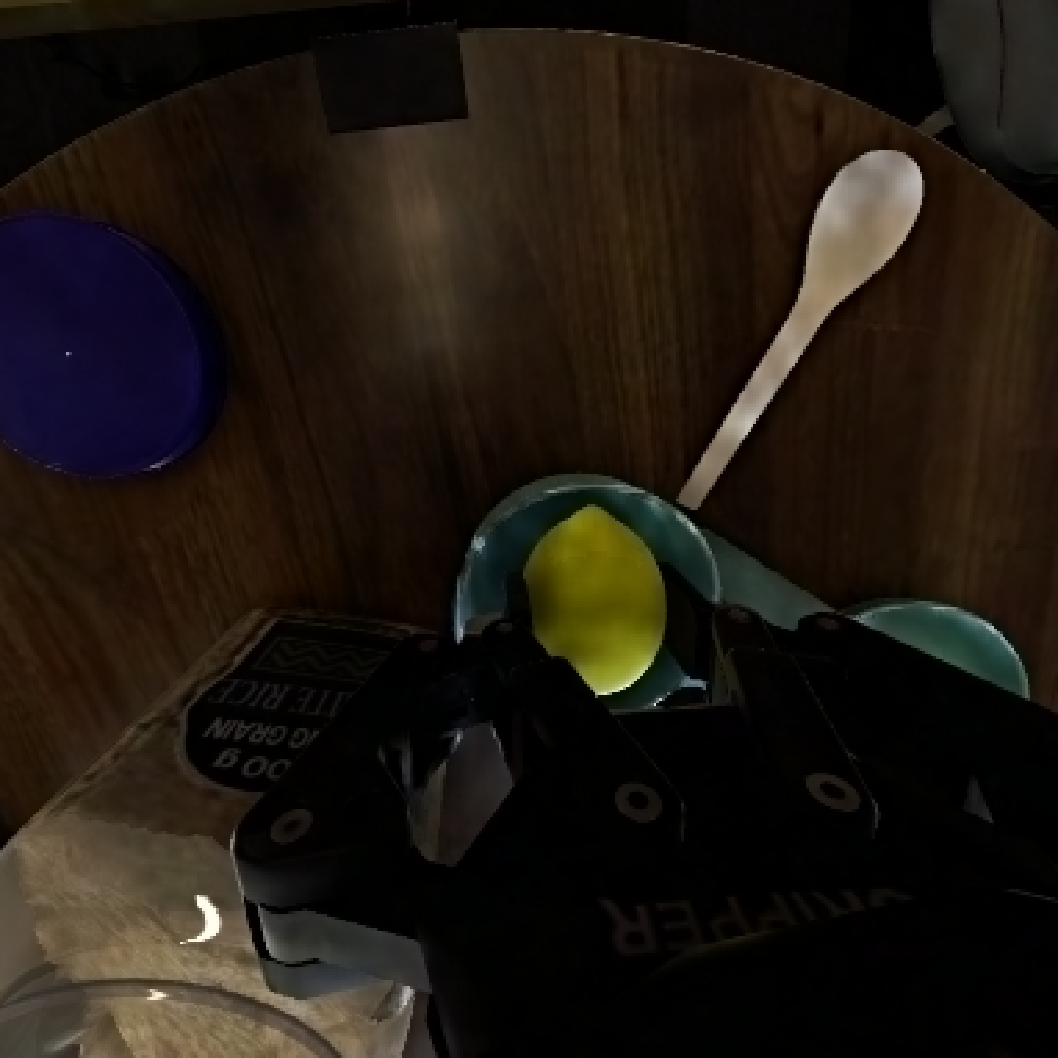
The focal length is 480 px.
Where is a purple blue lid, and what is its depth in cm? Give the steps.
Position in the image: (117, 325)
Edge pixels: (81, 218), (81, 476)
Span in pixels = 476 - 218 = 258 px
True span: about 9.1 cm
Depth = focal length * true span / span in pixels = 480 * 9.1 / 258 = 16.9 cm
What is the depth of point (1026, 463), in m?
0.217
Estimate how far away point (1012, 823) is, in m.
0.073
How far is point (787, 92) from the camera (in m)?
0.176
